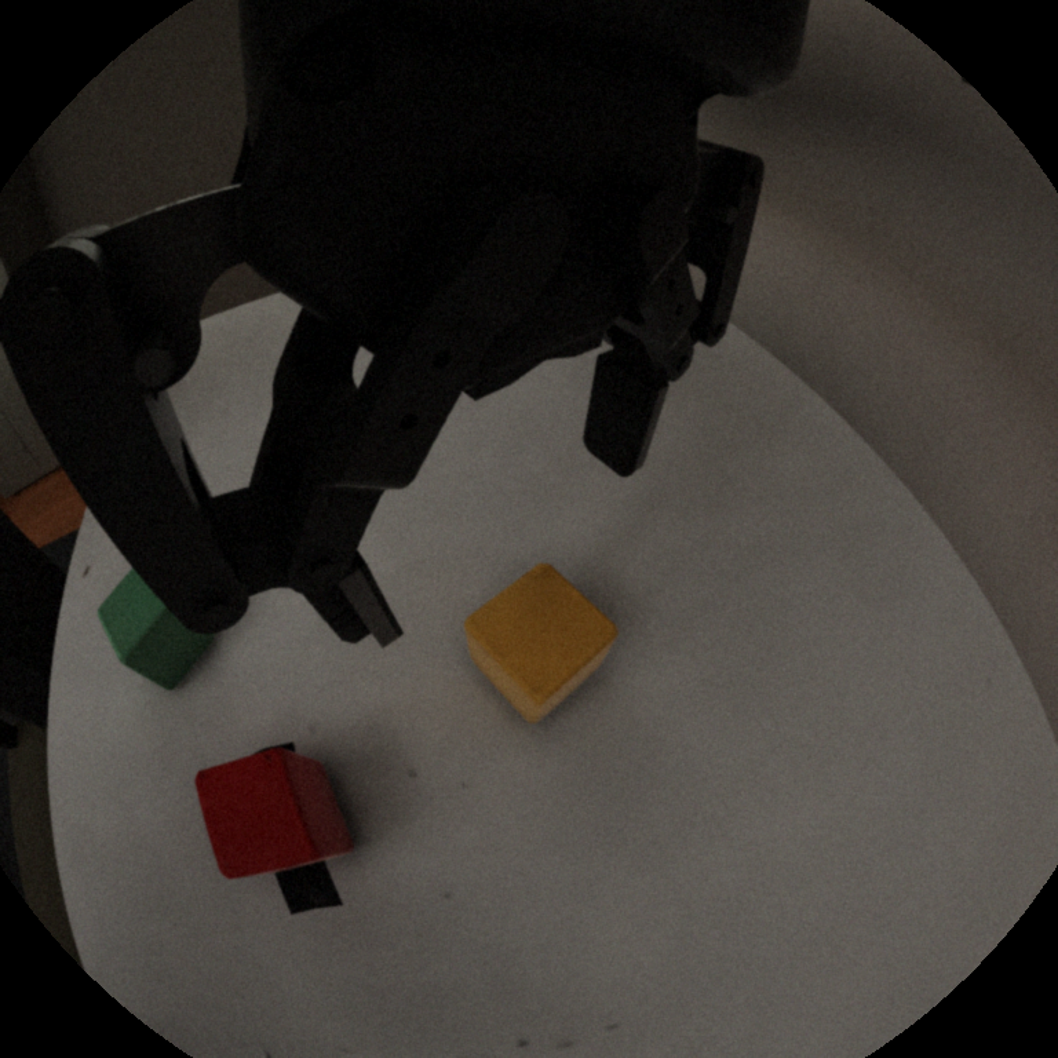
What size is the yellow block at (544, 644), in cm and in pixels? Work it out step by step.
Real span ~ 5.4 cm
Edges: (498, 593), (580, 683)
Span in the image = sqrt((580 - 498)**2 + (683 - 593)**2) = 122 px
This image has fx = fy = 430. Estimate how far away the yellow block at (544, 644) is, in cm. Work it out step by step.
Distance from the camera = focal length * real span / span in the image = 430 * 5.4 / 122 = 19.0 cm
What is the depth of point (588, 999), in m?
0.108
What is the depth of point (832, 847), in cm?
14.6
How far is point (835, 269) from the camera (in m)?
0.310
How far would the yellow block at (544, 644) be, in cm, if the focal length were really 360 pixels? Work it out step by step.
Distance from the camera = focal length * real span / span in the image = 360 * 5.4 / 122 = 15.9 cm
